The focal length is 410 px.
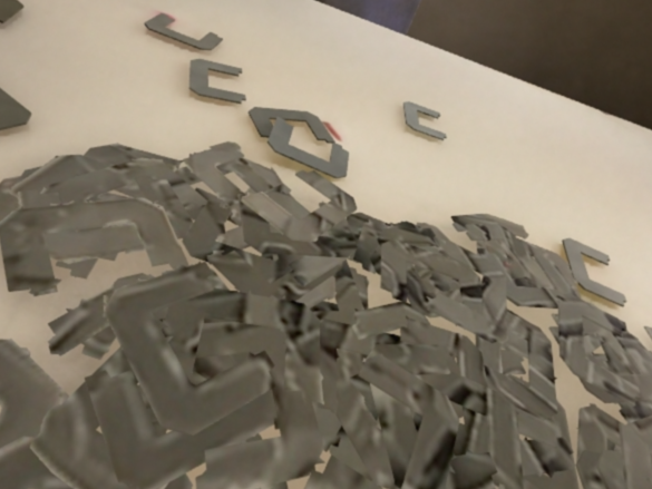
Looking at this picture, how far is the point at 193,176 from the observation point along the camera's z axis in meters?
0.102

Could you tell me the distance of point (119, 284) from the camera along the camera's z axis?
2.83 inches

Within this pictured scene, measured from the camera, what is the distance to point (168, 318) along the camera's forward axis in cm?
6.5

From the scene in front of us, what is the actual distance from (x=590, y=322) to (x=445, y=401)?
5.7 centimetres

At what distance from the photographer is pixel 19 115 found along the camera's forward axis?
0.098 metres

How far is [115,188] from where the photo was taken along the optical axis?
0.273 ft

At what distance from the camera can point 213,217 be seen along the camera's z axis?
9.1 cm

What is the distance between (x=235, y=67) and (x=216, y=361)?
122 mm

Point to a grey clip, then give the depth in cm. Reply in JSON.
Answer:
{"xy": [614, 473], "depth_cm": 7.4}

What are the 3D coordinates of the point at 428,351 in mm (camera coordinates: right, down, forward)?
(19, 20, 77)

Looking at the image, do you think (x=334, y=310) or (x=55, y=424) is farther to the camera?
(x=334, y=310)

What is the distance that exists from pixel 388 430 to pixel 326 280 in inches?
1.39

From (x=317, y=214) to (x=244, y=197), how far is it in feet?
0.055

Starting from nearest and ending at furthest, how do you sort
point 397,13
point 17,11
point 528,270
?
point 528,270, point 17,11, point 397,13

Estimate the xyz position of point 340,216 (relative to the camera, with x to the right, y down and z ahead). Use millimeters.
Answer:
(3, -7, 98)

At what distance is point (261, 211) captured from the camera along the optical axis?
0.295 feet

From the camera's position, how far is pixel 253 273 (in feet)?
0.268

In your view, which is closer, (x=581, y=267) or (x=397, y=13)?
(x=581, y=267)
